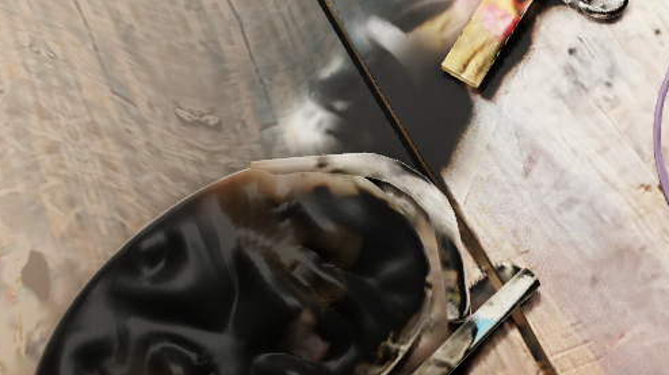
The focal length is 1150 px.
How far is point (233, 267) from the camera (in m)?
1.01
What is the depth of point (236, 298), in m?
1.00
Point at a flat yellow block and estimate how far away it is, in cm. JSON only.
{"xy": [512, 2], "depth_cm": 110.7}
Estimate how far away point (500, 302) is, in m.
1.02
